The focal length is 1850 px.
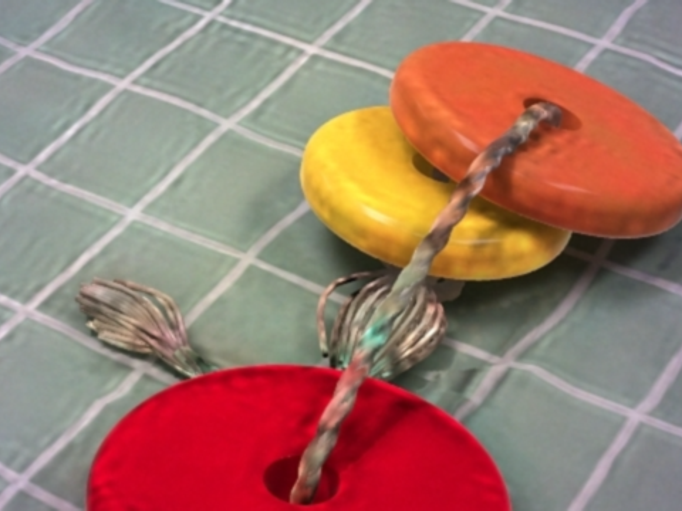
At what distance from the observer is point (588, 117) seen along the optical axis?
0.510 m

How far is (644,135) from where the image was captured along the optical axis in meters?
0.512

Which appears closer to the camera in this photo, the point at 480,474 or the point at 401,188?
the point at 480,474

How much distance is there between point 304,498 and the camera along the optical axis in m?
0.411

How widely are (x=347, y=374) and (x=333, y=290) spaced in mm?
63

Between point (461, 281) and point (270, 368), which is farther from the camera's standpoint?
point (461, 281)

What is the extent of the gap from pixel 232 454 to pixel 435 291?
0.091 metres

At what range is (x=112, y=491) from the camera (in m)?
0.403

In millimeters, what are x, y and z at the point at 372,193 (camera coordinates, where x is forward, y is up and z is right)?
(476, 16, 8)

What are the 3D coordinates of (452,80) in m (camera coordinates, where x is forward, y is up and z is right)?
(0.499, 0.047, 0.030)

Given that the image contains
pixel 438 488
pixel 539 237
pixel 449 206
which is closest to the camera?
pixel 438 488

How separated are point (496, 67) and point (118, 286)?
0.406ft

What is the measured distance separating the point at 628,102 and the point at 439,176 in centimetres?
7.0

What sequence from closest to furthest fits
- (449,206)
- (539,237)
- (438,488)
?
(438,488)
(449,206)
(539,237)

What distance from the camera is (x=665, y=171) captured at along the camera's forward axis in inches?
19.49

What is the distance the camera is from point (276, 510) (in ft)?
1.322

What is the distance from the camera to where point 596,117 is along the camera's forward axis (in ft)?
1.679

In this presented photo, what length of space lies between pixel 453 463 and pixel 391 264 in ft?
0.256

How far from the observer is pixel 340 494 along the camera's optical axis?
1.343ft

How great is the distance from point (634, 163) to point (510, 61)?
0.179 ft

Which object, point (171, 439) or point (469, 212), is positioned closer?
point (171, 439)

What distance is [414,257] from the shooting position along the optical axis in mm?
439

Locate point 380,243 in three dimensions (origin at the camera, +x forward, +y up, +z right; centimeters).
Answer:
(47.0, 0.3, 1.0)
